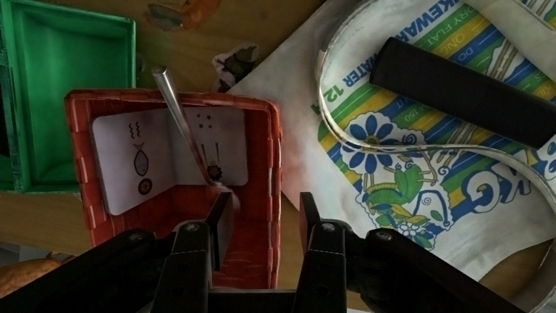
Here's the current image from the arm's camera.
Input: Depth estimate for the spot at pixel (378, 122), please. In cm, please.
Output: approximately 23.5 centimeters
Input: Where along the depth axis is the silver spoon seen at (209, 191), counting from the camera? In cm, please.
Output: approximately 24.2 centimeters
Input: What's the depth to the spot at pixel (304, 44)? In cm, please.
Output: approximately 21.8 centimeters
